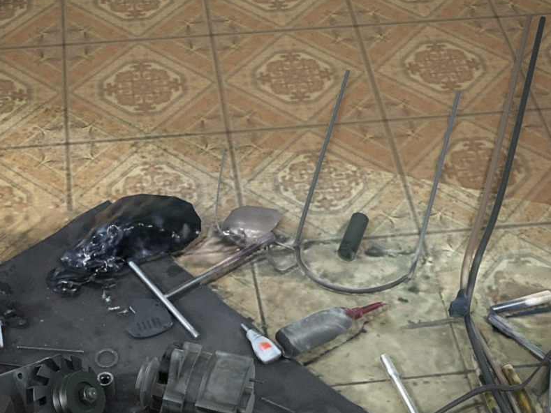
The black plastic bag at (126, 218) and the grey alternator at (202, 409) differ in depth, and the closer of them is the grey alternator.
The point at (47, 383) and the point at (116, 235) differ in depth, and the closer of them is the point at (47, 383).
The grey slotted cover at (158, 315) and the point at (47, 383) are twenty-eight centimetres apart.
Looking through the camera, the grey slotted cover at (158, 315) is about one hundred ninety-eight centimetres away.
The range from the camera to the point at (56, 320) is one hundred ninety-seven centimetres.
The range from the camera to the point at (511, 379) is one hundred ninety-two centimetres.
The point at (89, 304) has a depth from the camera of one hundred ninety-nine centimetres.
